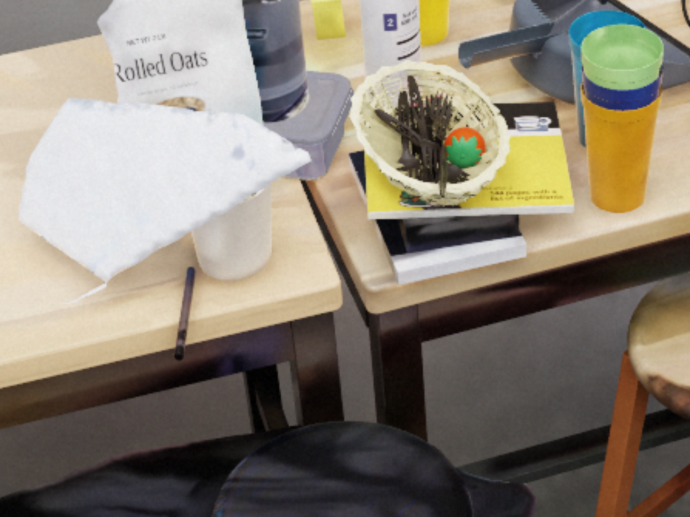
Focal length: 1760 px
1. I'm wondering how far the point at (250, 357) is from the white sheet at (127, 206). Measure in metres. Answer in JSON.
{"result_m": 0.23}
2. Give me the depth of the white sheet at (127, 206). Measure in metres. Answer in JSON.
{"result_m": 1.89}
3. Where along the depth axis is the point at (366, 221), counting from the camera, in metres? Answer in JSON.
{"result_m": 2.00}
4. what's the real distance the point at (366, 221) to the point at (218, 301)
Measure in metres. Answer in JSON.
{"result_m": 0.20}
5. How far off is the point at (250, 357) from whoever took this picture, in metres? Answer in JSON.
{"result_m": 1.98}
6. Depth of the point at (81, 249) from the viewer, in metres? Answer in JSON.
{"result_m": 1.92}
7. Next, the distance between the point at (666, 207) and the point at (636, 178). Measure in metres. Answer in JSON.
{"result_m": 0.06}
